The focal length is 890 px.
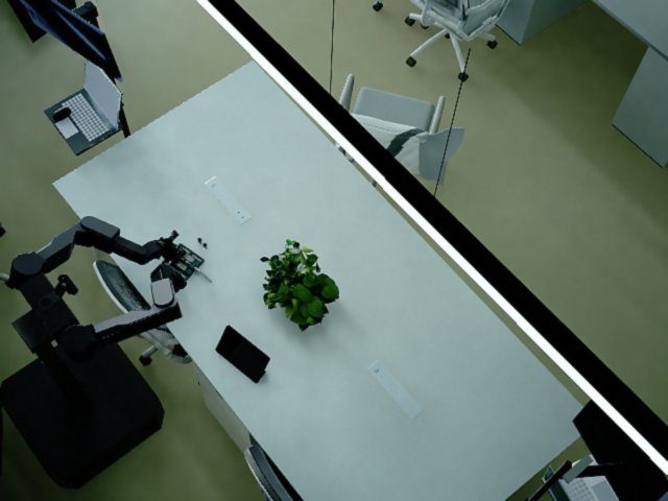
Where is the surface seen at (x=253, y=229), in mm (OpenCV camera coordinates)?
(-382, -101, 4202)

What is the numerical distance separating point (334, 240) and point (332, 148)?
52.2 centimetres

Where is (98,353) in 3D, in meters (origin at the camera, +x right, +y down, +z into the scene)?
(-1.166, 0.509, 4.414)

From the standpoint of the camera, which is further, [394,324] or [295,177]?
[295,177]

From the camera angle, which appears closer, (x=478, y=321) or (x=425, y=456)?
(x=425, y=456)

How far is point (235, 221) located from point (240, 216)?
0.036 metres

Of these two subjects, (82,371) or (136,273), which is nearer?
(136,273)

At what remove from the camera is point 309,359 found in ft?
12.791

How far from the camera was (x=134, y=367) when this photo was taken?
14.381ft

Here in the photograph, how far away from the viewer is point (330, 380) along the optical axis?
12.650ft

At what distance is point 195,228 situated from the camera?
4.196 meters

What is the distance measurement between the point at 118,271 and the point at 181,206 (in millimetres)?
441

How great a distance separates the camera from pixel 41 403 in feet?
14.061

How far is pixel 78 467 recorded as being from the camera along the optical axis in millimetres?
4147

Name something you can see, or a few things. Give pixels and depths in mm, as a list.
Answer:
- black screen (254,356): 3801 mm
- light grey flat strip (220,190): 4295 mm
- green potted plant (310,288): 3827 mm
- laptop (89,122): 4326 mm

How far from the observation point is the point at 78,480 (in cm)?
423.0

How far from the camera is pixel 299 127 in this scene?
14.720ft

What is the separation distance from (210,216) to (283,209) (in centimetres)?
34.8
